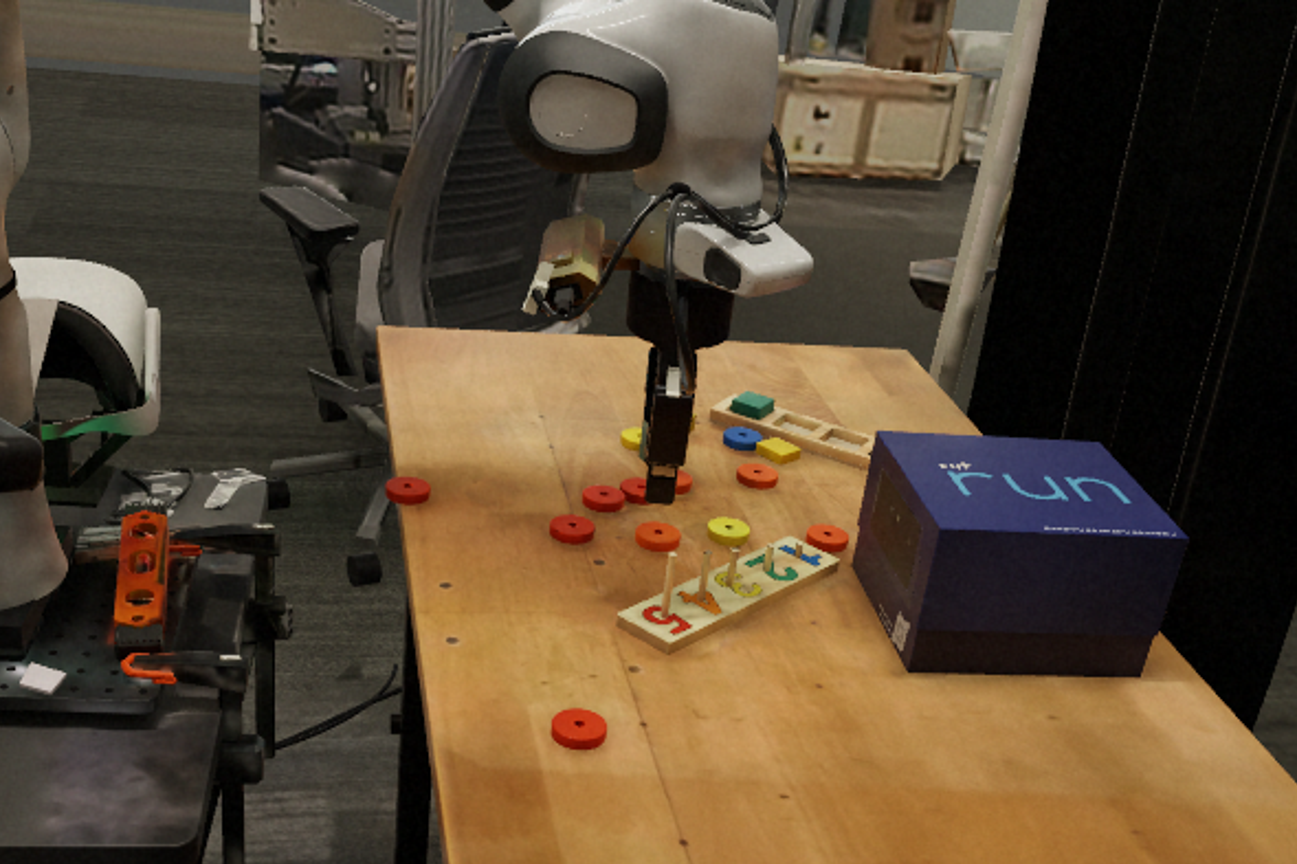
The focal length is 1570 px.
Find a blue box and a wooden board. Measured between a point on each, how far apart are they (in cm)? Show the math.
Blue box: pixel (939, 552), depth ≈ 110.7 cm
Wooden board: pixel (847, 442), depth ≈ 151.6 cm
Difference across the image ≈ 12.8 cm
Depth difference = 151.6 − 110.7 = 40.9 cm
Straight-line distance = √(difference across the image² + depth difference²) = √(12.8² + 40.9²) = 42.9 cm
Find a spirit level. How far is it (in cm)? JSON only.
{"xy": [150, 544], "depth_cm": 132.9}
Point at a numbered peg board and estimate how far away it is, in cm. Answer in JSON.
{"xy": [722, 603], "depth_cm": 119.5}
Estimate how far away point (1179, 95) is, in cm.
134.0
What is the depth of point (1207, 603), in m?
1.367
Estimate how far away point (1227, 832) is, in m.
1.033
